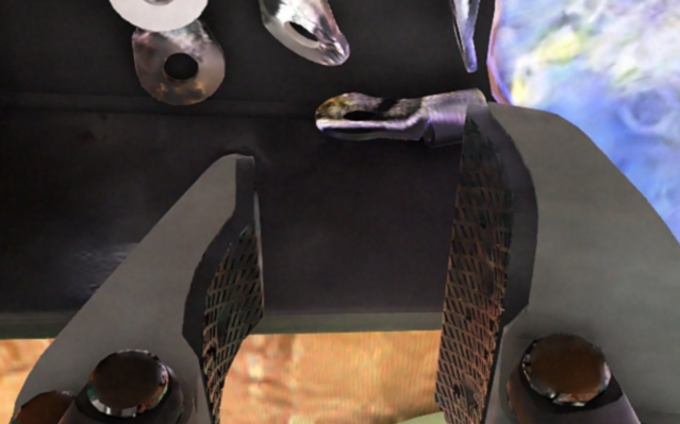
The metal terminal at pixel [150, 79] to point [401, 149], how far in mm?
Roughly 66 millimeters.
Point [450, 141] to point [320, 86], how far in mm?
Roughly 36 millimeters.
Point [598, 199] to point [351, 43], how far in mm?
Roughly 137 millimeters.
